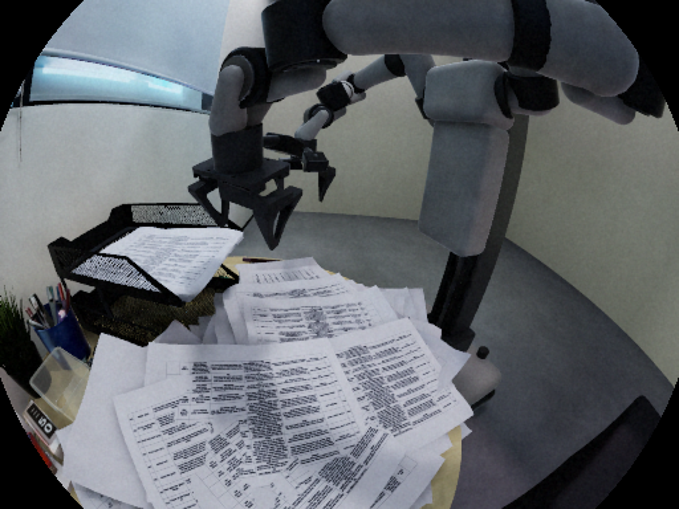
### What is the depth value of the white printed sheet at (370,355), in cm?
36.6

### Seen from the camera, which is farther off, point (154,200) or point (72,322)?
point (154,200)

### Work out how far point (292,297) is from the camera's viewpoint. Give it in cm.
49.3

